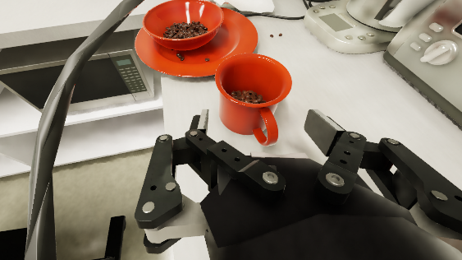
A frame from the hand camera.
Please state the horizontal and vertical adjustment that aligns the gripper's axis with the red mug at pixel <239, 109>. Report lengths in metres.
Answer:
Left by 0.009 m, down by 0.015 m
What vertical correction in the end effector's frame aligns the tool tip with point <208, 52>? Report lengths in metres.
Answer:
Up by 0.020 m
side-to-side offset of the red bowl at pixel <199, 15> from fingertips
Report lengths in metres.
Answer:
Left by 0.077 m
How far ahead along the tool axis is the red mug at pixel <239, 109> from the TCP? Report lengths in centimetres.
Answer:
3.3 cm
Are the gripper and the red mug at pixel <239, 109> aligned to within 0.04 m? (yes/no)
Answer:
Yes
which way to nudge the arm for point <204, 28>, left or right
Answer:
Left
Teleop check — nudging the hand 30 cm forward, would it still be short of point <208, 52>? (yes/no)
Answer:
No
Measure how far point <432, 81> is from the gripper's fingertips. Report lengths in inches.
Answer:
12.1 in
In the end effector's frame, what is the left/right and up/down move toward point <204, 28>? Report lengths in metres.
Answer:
Left by 0.064 m, up by 0.063 m
